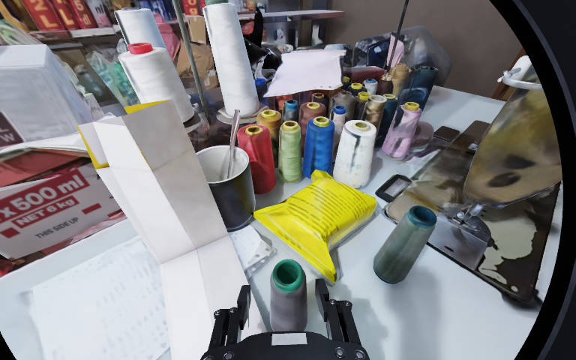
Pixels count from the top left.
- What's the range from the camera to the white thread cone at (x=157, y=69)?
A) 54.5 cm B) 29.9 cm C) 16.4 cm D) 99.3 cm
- B
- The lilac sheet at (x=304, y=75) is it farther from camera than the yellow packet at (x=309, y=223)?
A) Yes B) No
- A
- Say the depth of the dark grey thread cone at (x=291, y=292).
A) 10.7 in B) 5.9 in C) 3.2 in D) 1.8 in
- B
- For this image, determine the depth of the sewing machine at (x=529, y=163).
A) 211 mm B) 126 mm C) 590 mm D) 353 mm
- A
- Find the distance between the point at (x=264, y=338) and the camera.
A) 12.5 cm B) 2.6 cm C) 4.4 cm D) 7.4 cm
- A
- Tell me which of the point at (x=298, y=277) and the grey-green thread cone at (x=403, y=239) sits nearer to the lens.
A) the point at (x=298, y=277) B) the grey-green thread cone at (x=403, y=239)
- A
